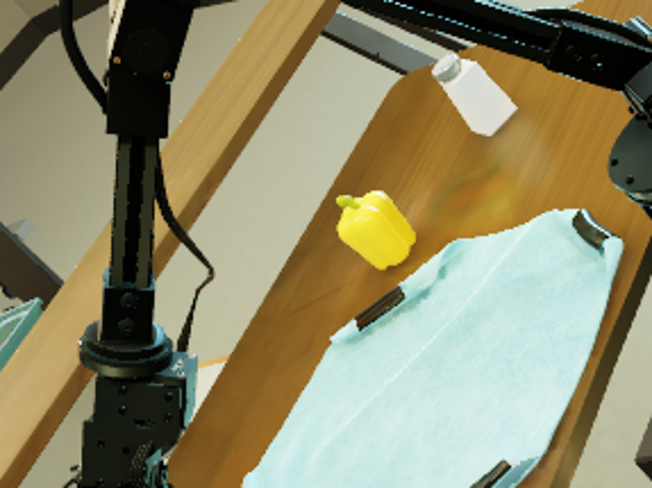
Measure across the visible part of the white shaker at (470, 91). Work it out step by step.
True span: about 7.2 cm
Endpoints: (441, 59), (499, 124)
Span in pixels = sqrt((499 - 441)^2 + (124 - 59)^2) = 87 px
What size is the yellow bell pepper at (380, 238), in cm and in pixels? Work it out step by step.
True span: about 6.7 cm
Endpoints: (348, 195), (399, 263)
Span in pixels = sqrt((399 - 348)^2 + (263 - 195)^2) = 85 px
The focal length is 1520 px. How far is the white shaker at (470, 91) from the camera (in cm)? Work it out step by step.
Depth = focal length * true span / span in pixels = 1520 * 7.2 / 87 = 125.8 cm
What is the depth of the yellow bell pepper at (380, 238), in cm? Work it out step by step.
Depth = focal length * true span / span in pixels = 1520 * 6.7 / 85 = 119.8 cm
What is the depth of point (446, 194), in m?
1.247
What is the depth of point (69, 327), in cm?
117.5
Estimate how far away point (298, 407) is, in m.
1.135
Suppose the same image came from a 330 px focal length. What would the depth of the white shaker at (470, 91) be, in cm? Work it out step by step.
Depth = focal length * true span / span in pixels = 330 * 7.2 / 87 = 27.3 cm
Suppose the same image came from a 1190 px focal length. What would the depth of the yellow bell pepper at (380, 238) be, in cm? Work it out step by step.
Depth = focal length * true span / span in pixels = 1190 * 6.7 / 85 = 93.8 cm
